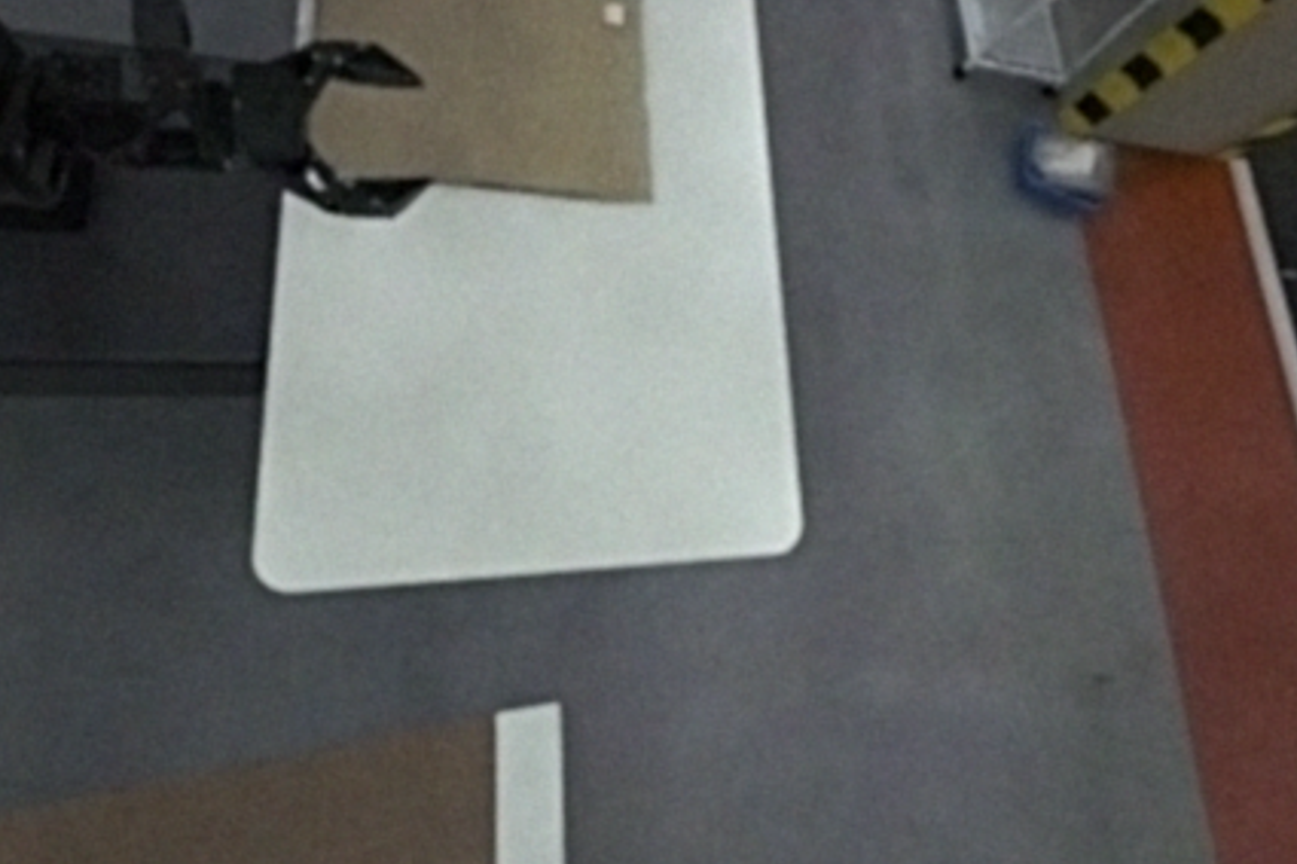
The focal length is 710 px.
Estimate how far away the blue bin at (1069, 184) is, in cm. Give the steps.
Real size ≈ 32.3 cm
Edge pixels: (1016, 154), (1113, 185)
Apparent size = √((1113 − 1016)² + (185 − 154)²) = 102 px
Depth = focal length × real size / apparent size = 710 × 32.3 / 102 = 224.8 cm
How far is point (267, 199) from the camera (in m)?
1.238
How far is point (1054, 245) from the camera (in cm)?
229.8
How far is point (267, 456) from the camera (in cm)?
73.2
